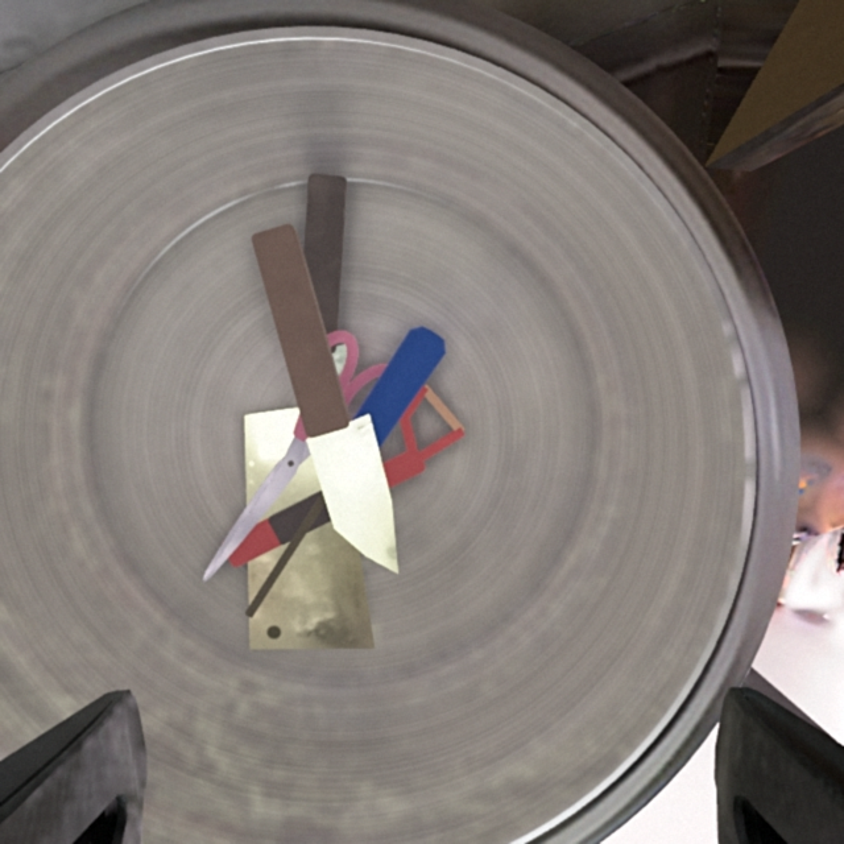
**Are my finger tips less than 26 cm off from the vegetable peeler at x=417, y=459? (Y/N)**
N

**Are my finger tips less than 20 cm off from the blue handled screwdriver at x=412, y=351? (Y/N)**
N

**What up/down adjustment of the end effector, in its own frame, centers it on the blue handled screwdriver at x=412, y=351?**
6.4 cm down

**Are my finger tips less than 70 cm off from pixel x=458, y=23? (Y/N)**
Y

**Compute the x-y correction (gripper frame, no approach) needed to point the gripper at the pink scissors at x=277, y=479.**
9.4 cm to the left, 14.6 cm down

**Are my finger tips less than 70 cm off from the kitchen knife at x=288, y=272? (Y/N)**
Y

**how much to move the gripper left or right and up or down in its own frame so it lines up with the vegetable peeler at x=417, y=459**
0.2 cm to the left, 13.7 cm down

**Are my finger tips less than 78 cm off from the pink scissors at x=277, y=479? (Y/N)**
Y

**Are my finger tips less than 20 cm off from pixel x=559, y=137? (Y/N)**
N

